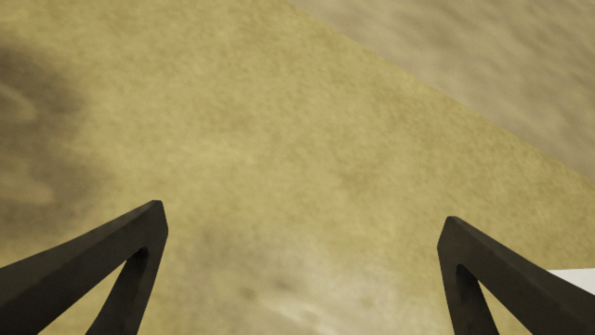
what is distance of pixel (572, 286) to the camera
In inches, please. 3
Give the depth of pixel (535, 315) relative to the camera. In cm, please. 7
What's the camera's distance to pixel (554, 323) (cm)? 6
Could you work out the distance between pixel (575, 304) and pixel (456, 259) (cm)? 4
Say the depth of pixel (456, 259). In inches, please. 4
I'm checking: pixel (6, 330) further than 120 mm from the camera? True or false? false
